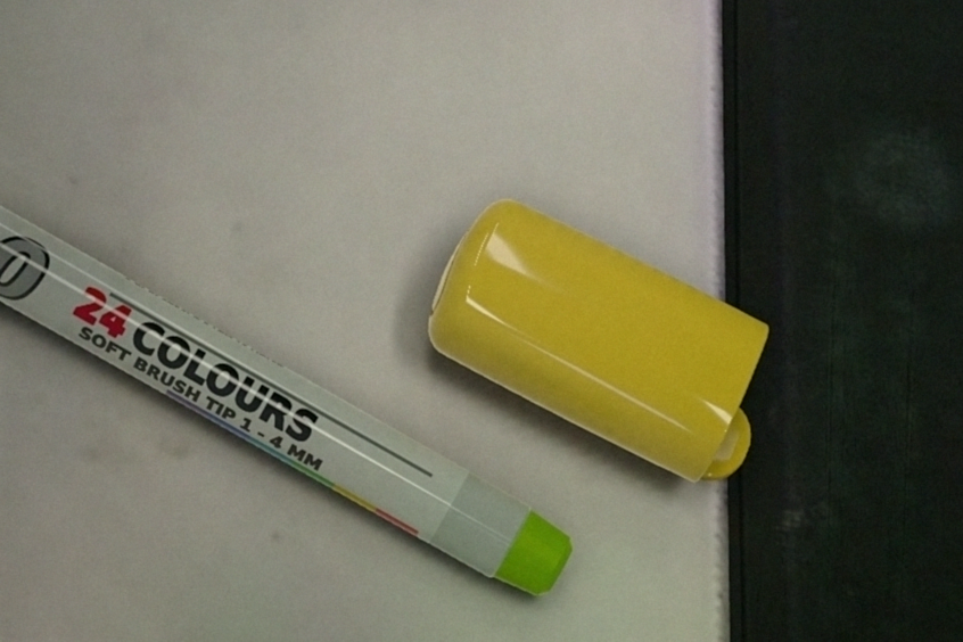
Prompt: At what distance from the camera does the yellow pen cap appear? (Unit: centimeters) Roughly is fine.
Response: 52cm

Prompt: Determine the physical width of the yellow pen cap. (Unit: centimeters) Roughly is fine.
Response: 2cm

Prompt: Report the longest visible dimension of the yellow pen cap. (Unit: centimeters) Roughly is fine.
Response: 4cm

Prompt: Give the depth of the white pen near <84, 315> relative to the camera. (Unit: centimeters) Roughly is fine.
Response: 50cm

